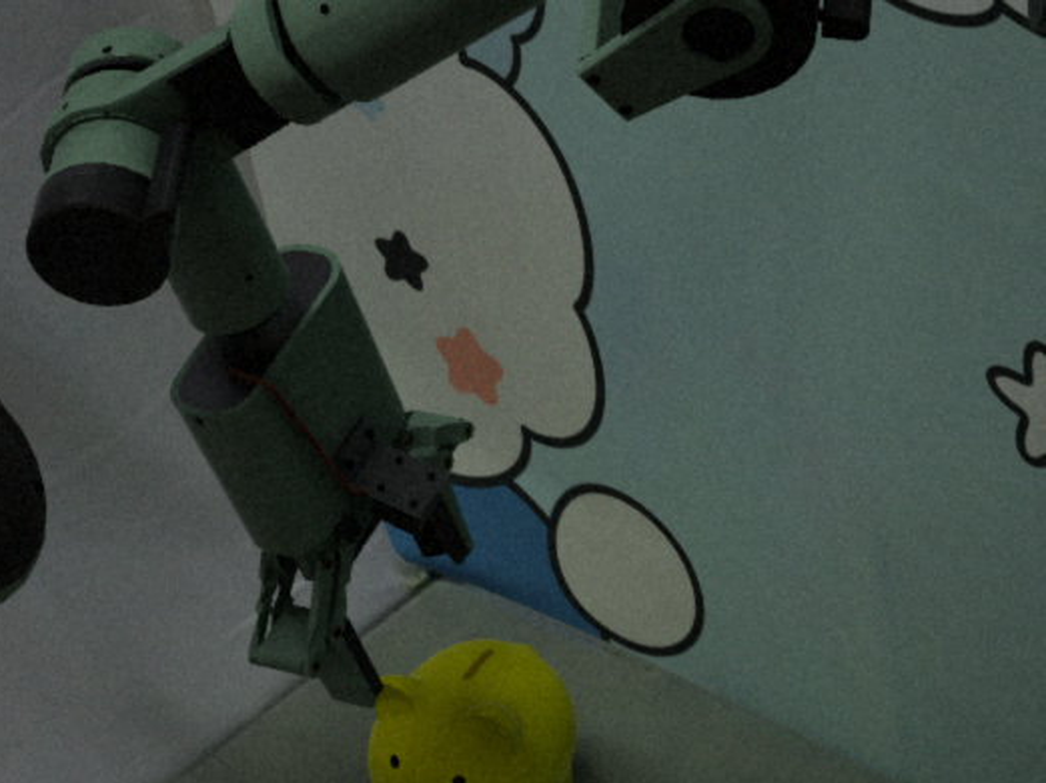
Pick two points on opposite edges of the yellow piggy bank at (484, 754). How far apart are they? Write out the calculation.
True span ≈ 9.6 cm
Endpoints: (368, 745), (570, 761)
Span in the image = √((570 − 368)² + (761 − 745)²) = 203 px
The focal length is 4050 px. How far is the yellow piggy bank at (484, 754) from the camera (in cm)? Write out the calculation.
Distance from the camera = focal length × true span / span in the image = 4050 × 9.6 / 203 = 191.5 cm
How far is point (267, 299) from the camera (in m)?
1.669
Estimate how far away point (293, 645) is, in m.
1.759
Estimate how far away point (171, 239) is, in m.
1.549
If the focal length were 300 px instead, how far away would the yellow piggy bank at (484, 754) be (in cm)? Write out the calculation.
Distance from the camera = focal length × true span / span in the image = 300 × 9.6 / 203 = 14.2 cm
